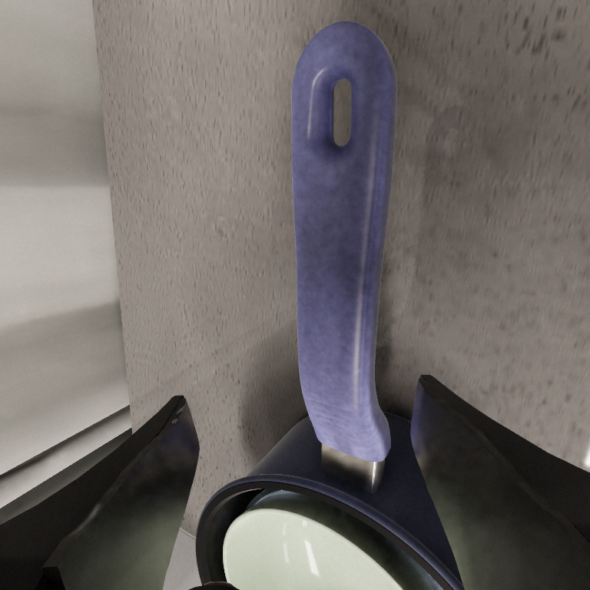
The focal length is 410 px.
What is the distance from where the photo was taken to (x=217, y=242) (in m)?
0.281

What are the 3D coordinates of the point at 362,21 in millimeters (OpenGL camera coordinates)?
(33, 133, -199)

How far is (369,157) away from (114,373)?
35.7cm

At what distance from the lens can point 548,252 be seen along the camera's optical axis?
0.185 meters

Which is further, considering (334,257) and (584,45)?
(584,45)

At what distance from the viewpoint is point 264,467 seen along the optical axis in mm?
221

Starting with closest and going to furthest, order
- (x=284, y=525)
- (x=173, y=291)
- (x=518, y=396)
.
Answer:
1. (x=518, y=396)
2. (x=284, y=525)
3. (x=173, y=291)

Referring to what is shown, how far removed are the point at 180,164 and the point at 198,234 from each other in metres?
0.048

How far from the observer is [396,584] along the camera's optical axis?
17.5cm

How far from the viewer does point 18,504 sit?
381 mm

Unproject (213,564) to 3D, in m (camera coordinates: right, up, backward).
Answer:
(-0.049, -0.161, -0.245)

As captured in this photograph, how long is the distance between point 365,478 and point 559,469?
0.126 metres

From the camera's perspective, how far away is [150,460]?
0.286 ft

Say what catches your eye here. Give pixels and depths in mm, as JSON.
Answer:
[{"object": "dark blue saucepan", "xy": [382, 489], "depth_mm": 187}]

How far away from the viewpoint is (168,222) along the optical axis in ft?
0.981

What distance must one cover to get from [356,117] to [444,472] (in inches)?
3.75

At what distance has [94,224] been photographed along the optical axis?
343 mm

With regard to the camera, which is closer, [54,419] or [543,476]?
[543,476]
